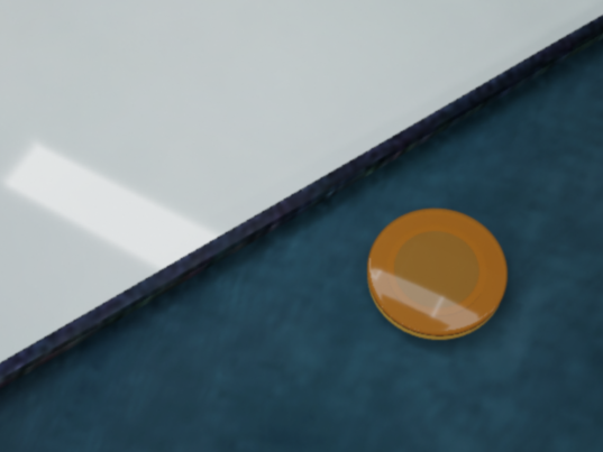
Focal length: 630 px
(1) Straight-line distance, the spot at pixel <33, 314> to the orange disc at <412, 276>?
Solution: Around 3.5 inches, point to point.
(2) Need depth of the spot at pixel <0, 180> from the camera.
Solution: Estimated at 6.6 inches.
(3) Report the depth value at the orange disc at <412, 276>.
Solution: Roughly 5.4 inches.
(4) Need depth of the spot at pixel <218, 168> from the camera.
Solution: I'd estimate 6.3 inches.
